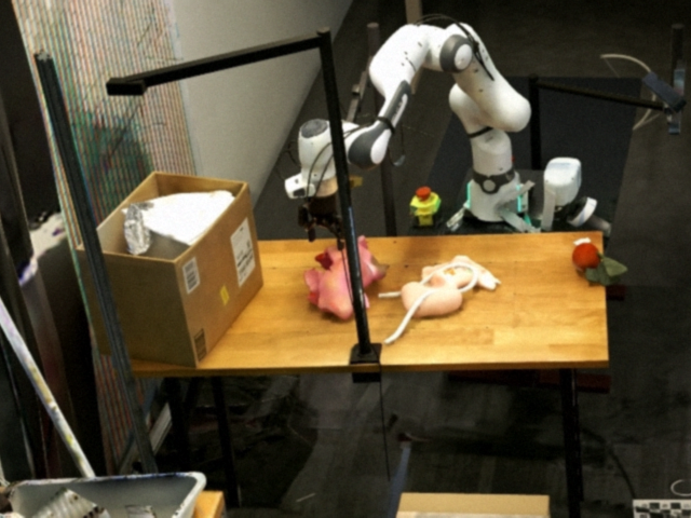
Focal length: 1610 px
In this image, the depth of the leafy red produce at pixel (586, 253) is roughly 4.12 meters.
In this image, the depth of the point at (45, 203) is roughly 3.98 meters.
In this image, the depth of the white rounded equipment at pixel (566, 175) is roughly 4.42 meters.
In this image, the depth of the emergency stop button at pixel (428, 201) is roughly 4.66 meters.
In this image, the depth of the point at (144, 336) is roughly 3.98 meters.
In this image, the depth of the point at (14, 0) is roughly 4.09 meters.
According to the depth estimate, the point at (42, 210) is 3.98 meters from the camera.
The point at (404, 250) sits 4.34 meters from the camera.
